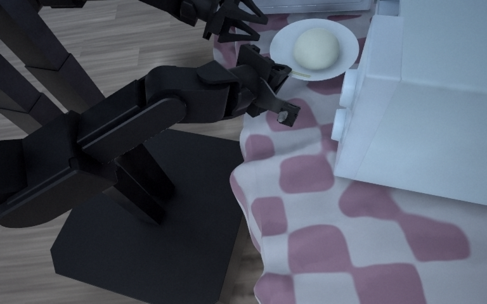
[request] the steamed bun how wide
[reply] about 80 mm
[request] Estimate how far from the lens the steamed bun is.
[reply] about 540 mm
